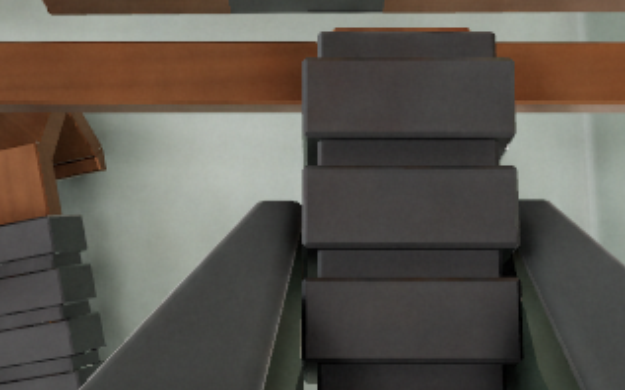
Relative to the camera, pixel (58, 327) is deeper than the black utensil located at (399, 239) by 3.8 in.
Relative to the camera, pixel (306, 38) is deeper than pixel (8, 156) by 1.2 in.
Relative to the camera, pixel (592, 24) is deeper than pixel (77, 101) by 3.8 in.
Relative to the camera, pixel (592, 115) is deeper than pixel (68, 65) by 3.7 in.
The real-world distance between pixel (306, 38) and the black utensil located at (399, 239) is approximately 5.3 in.
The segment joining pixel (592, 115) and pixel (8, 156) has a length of 3.7 in.
